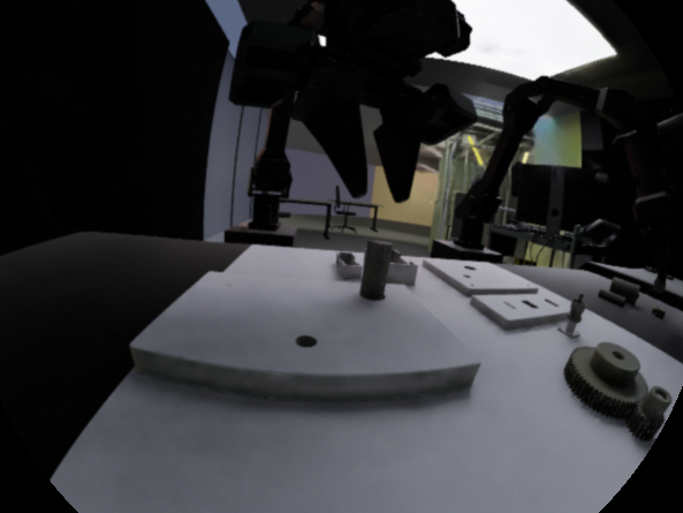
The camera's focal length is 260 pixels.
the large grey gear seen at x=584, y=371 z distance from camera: 8.2 cm
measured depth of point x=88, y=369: 6.9 cm
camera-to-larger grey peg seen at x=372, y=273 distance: 15.7 cm
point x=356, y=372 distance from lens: 8.9 cm
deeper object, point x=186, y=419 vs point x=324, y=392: point x=324, y=392
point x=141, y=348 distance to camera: 7.5 cm
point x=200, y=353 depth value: 8.4 cm
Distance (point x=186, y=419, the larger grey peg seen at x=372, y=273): 12.7 cm
